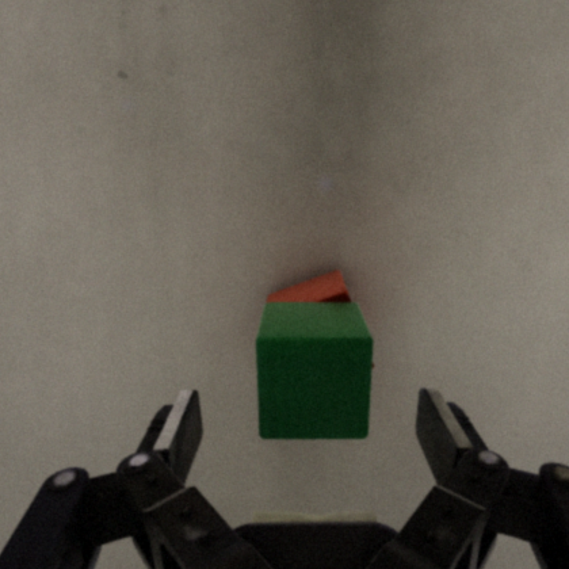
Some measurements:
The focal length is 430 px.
what depth is the spot at pixel 393,411 at
I need it in millimeters.
Answer:
298
How far are the red cube at 328,286 and the green cube at 312,375 from each other (millimeters)?
Answer:
72
Quick sanity check: the red cube at 328,286 more than 300 millimeters out from the camera?
Answer:
nope
Identify the one closer to the camera: the green cube at 312,375 or the spot at pixel 229,128.
Answer:
green cube at 312,375
By what amount is the spot at pixel 251,130 deeper than the spot at pixel 134,468 (millimeters)?
Answer:
130
Which of these two is further from the camera: the spot at pixel 274,324, the spot at pixel 110,4?
Answer:
spot at pixel 110,4
distance the spot at pixel 110,4 and the spot at pixel 256,454
I need it in millimeters.
Answer:
295
Please give distance of the spot at pixel 229,128 from the spot at pixel 251,130. I need it in millimeters.
Answer:
13
